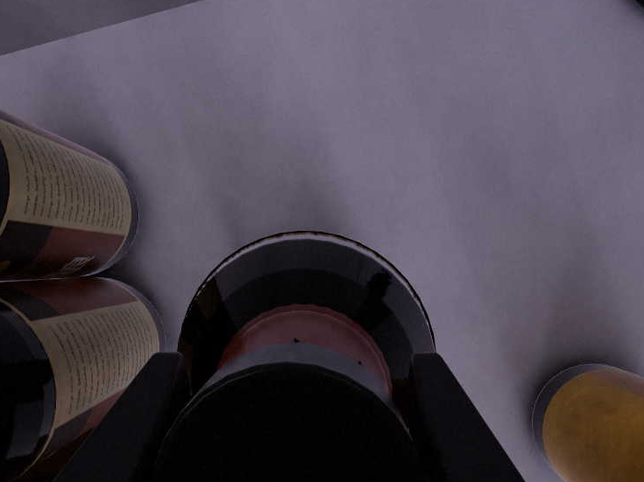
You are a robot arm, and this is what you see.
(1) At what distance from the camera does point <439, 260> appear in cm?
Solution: 34.5
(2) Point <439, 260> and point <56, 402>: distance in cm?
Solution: 21.0
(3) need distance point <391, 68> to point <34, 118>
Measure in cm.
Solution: 19.8
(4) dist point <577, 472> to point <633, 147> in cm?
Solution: 18.0
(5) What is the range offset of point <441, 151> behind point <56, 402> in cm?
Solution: 14.1
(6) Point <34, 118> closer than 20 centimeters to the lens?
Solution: Nope.
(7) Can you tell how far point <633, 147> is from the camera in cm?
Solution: 34.6
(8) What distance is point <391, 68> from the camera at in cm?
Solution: 34.7
